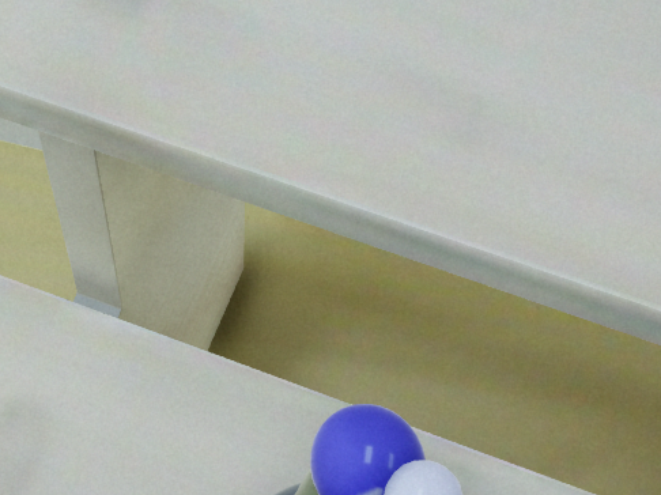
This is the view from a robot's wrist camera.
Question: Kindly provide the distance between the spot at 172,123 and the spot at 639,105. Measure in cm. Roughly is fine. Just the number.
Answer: 7

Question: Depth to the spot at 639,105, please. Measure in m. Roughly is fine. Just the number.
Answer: 0.18

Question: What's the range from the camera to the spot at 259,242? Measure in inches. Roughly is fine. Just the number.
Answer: 14

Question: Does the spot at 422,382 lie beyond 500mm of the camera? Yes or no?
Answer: no

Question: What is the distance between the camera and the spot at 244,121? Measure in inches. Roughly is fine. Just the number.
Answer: 7

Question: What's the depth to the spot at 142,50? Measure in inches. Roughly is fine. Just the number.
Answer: 7

